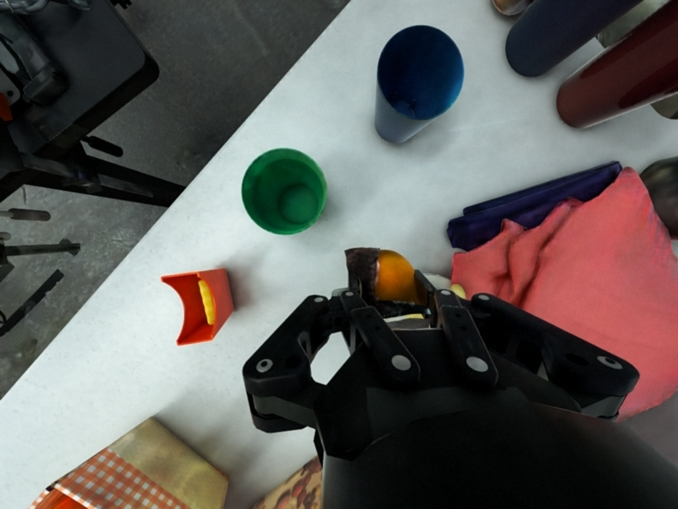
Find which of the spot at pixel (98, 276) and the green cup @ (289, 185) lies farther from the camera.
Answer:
the spot at pixel (98, 276)
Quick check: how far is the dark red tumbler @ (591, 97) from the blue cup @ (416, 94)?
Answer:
~19 centimeters
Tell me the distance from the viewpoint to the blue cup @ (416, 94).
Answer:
~25 centimeters
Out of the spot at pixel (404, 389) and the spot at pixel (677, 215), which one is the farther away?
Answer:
the spot at pixel (677, 215)
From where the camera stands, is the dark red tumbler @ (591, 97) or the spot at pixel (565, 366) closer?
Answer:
the spot at pixel (565, 366)
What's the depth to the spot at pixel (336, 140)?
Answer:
~27 centimeters
